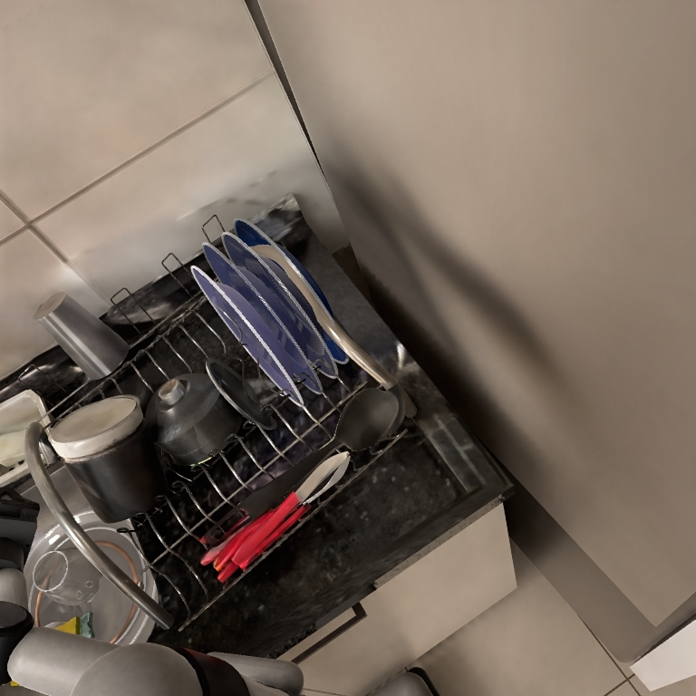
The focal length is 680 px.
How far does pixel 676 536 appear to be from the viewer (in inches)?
26.94

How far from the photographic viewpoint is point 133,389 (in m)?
1.056

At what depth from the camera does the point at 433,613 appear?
4.088 ft

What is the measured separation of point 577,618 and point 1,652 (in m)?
1.285

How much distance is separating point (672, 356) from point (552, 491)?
572 mm

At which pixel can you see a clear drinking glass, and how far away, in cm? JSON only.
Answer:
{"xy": [52, 578], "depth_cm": 98.5}

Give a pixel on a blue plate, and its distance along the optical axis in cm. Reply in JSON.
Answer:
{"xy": [267, 353], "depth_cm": 95.9}

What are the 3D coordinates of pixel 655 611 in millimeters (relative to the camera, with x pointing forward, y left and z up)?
(935, -423, -362)

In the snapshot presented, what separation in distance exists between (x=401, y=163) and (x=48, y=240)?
517 millimetres

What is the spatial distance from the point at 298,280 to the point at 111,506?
0.367 meters

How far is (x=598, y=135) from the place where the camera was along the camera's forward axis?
0.383m

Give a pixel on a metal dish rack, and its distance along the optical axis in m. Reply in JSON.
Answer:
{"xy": [37, 472], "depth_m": 0.820}

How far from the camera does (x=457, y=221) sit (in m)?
0.642

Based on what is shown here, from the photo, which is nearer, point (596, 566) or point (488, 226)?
point (488, 226)

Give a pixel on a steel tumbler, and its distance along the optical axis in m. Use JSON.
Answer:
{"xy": [60, 308], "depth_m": 0.906}

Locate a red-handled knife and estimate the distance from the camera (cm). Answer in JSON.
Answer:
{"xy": [328, 463], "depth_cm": 83.7}

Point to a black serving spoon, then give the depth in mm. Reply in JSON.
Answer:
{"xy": [364, 420], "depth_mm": 886}

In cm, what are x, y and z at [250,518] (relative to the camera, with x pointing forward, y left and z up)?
(82.5, 11.8, -20.7)

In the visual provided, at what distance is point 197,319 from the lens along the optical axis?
1.090 m

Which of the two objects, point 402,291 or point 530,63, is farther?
point 402,291

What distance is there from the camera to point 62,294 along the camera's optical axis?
0.930 metres

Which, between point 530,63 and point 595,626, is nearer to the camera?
point 530,63

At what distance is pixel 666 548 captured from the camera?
0.732 metres
